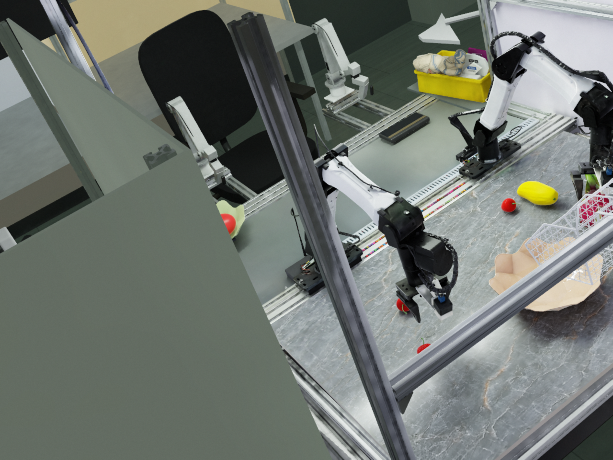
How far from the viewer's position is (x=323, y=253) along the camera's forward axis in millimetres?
891

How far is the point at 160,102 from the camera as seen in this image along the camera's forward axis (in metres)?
3.145

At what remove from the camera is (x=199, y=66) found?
3.215 m

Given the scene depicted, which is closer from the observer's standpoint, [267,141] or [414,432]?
[414,432]

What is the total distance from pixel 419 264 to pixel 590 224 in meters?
0.540

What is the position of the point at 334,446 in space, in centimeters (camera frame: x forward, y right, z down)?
(155.1, 6.1, 47.1)

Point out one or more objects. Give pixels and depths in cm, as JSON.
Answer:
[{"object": "yellow long fruit", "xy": [547, 194], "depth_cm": 188.4}, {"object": "yellow bin", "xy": [445, 85], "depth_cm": 254.6}, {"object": "rags", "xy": [421, 64], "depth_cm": 256.3}, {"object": "white wire rack", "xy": [577, 228], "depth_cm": 121.7}, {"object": "flat rectangular box", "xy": [409, 127], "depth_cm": 244.7}]

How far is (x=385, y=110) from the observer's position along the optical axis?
2.633 m

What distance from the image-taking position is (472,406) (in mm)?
1479

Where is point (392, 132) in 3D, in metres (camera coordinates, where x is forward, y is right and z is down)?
(2.452, 0.295, -0.333)

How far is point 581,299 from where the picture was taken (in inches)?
61.34

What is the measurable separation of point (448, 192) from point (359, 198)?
2.131ft

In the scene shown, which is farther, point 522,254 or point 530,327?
point 522,254

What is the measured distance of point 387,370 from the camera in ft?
5.337

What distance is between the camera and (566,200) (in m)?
1.918

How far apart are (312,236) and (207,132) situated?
2.479 metres

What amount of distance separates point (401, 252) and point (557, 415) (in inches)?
17.67

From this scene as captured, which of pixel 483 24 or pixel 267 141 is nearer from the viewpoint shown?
pixel 483 24
